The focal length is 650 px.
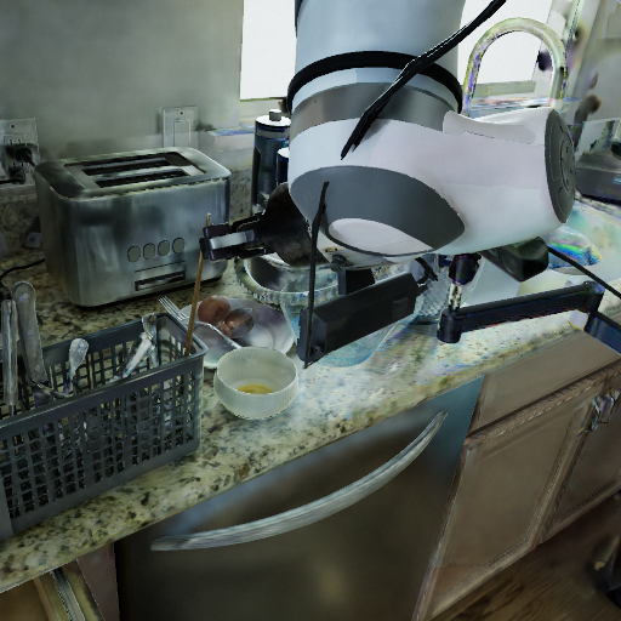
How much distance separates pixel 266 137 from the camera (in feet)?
3.886

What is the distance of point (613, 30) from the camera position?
1.857 metres

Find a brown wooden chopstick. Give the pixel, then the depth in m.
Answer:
(193,315), 0.673 m

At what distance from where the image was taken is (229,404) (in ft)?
2.617

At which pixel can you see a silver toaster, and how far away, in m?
(135, 240), 0.974 m

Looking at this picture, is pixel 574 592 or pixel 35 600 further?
pixel 574 592

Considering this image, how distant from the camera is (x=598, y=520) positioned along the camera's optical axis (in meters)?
1.965

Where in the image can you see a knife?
(29,345)

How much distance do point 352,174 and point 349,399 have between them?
58.6 centimetres

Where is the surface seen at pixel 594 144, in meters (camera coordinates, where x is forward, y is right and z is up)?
(2.049, 0.897, 0.522)

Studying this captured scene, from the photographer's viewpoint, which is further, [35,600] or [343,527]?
[343,527]

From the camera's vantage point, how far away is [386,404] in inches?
35.01

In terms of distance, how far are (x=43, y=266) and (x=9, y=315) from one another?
50.9 cm

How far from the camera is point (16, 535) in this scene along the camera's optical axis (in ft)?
2.123

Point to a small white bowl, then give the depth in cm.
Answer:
(265,386), 86.7 cm

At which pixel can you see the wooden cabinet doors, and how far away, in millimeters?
(485, 483), 1309 millimeters

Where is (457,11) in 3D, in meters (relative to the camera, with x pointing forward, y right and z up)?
(0.362, 0.082, 0.166)

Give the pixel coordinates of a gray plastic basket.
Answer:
(146, 434)

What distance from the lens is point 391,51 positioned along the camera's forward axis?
0.332m

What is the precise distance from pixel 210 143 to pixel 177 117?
0.093 metres

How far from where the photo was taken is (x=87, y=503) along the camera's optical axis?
0.689m

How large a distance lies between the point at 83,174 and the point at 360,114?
75.9cm

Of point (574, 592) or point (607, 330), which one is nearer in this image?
point (607, 330)
